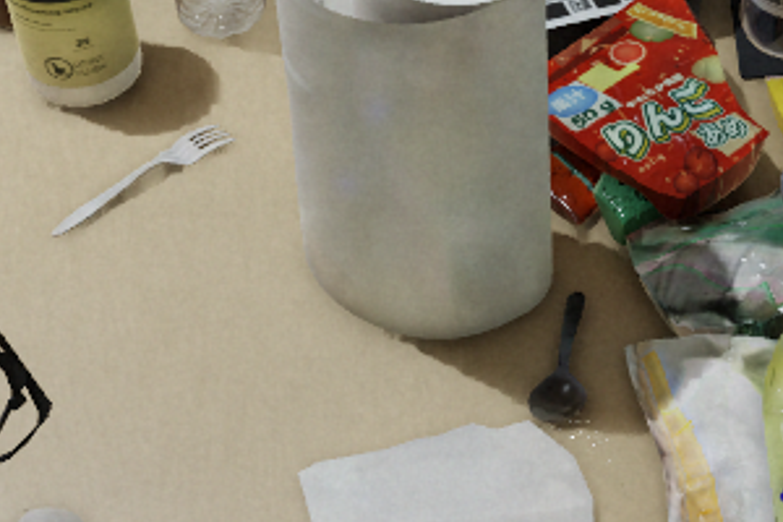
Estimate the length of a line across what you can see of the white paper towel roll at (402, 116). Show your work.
Actual span ≈ 16.2 cm
Opposite edges: (292, 129), (548, 100)
Span in the image = √((548 - 292)² + (129 - 100)²) = 258 px
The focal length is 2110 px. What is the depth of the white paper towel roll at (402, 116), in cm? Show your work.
Distance = focal length · actual span / span in the image = 2110 · 16.2 / 258 = 132.5 cm
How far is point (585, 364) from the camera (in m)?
1.38
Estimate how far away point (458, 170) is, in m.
1.28
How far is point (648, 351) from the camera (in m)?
1.36
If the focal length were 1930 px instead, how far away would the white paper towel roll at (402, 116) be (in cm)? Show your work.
Distance = focal length · actual span / span in the image = 1930 · 16.2 / 258 = 121.2 cm
